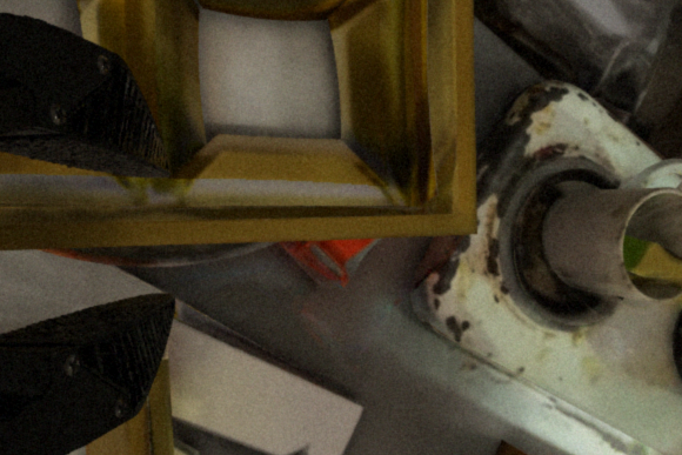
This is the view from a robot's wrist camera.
For alignment with the yellow brush, the direction of travel is right.
For alignment with the white mug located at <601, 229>, the direction of travel is right.
For alignment with the dark round ring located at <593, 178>, the direction of travel is right.
For alignment with point <158, 385>, the direction of travel is left.
